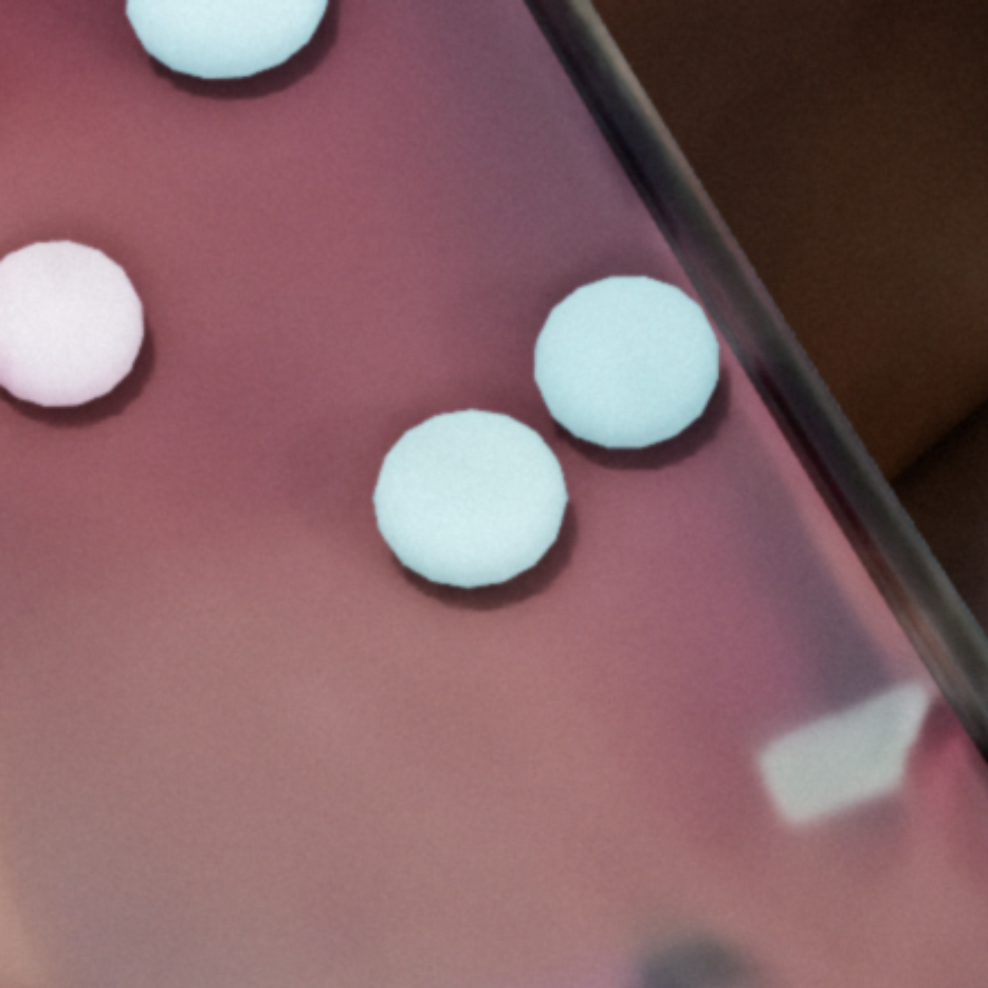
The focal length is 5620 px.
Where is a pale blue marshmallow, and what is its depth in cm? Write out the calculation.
Location: (477, 504)
Opposite edges: (377, 514), (563, 483)
Span in the image = sqrt((563 - 377)^2 + (514 - 483)^2) = 189 px
Real span: about 2.3 cm
Distance from the camera = focal length * real span / span in the image = 5620 * 2.3 / 189 = 68.4 cm
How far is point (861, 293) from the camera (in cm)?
134.6
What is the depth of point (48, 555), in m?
0.695
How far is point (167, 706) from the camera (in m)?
0.683
